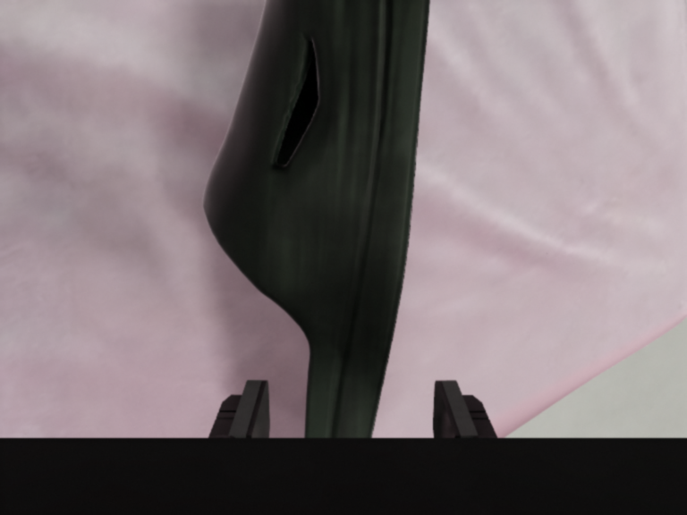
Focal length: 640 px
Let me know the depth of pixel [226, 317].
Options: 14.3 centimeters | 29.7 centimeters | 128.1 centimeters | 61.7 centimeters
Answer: 29.7 centimeters
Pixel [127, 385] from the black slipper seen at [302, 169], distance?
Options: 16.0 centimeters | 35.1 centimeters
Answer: 16.0 centimeters
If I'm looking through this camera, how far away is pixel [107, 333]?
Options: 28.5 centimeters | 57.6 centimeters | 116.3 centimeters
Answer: 28.5 centimeters
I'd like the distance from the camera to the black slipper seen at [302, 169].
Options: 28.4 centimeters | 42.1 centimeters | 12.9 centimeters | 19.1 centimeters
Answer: 19.1 centimeters
